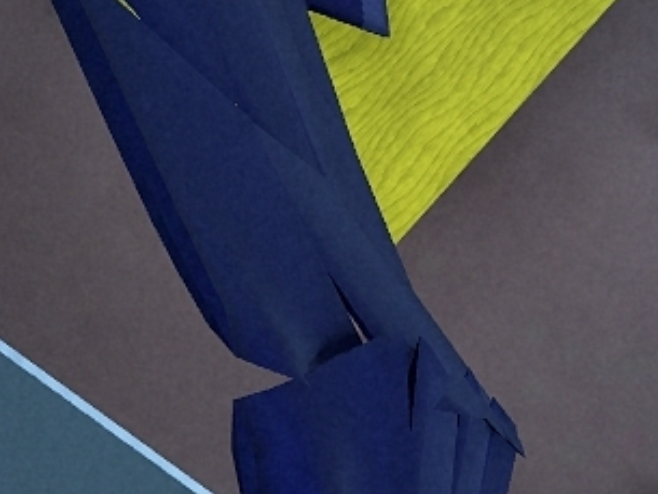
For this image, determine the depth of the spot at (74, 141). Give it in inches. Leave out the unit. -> 28.6
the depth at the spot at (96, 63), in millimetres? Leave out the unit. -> 200
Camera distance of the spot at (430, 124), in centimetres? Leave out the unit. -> 64.2
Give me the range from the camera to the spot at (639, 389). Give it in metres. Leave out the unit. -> 0.739
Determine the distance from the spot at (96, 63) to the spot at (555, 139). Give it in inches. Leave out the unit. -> 21.4
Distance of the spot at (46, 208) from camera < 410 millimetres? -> No
